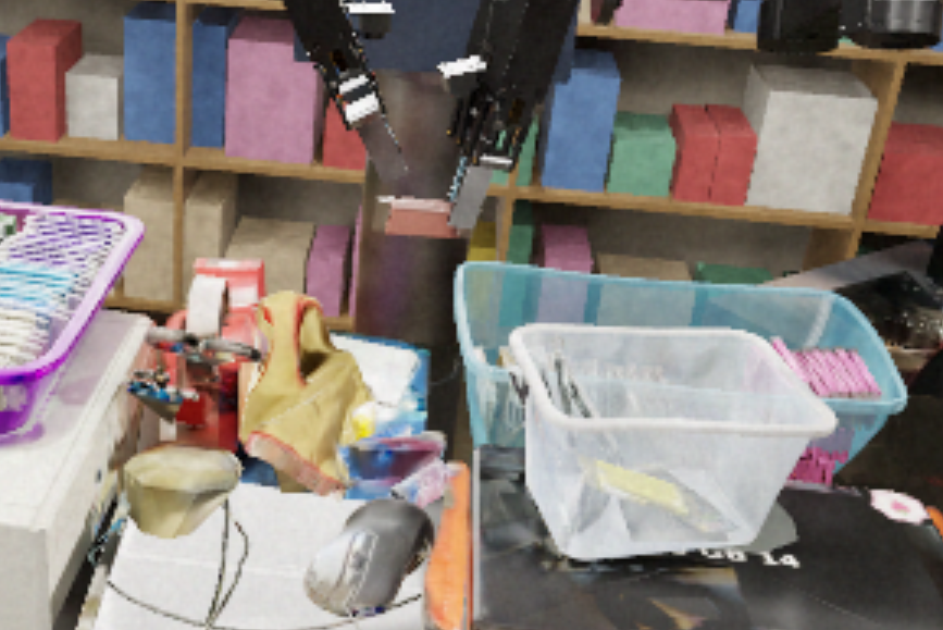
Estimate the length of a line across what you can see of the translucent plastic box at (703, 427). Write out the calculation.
Real size ≈ 20.6 cm
Edge pixels: (528, 445), (834, 415)
Size in pixels = √((834 - 528)² + (445 - 415)²) = 307 px
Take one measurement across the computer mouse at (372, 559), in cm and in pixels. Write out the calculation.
Real size ≈ 6.0 cm
Edge pixels: (339, 532), (401, 583)
Size in pixels = √((401 - 339)² + (583 - 532)²) = 80 px
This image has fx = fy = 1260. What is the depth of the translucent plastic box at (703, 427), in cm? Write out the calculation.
Depth = focal length · real size / size in pixels = 1260 · 20.6 / 307 = 84.5 cm
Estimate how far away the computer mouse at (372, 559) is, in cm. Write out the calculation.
Depth = focal length · real size / size in pixels = 1260 · 6.0 / 80 = 94.5 cm
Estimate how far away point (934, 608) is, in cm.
84.9
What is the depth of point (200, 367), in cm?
98.8
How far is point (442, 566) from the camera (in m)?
0.88
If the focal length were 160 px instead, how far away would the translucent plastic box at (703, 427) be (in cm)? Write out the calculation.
Depth = focal length · real size / size in pixels = 160 · 20.6 / 307 = 10.7 cm
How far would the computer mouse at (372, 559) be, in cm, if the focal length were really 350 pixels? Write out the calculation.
Depth = focal length · real size / size in pixels = 350 · 6.0 / 80 = 26.2 cm
